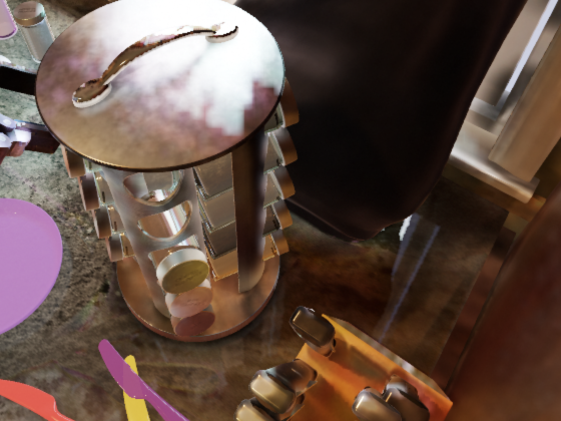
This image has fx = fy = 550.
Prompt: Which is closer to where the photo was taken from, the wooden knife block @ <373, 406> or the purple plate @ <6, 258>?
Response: the wooden knife block

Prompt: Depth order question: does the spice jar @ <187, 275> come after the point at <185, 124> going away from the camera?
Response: yep

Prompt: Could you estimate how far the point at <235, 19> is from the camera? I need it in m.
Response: ~0.434 m

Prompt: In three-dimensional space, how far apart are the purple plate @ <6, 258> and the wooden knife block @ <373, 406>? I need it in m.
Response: ~0.547 m

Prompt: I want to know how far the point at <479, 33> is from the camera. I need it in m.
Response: ~0.438 m

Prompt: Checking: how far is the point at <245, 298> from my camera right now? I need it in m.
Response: ~0.648 m

